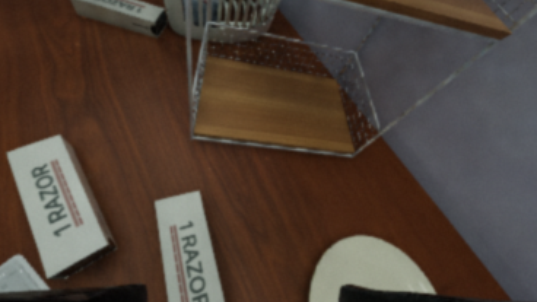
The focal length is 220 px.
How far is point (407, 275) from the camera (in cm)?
31.9
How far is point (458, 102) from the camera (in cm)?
33.4
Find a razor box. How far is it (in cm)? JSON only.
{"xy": [41, 172], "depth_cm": 26.1}
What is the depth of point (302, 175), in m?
0.376
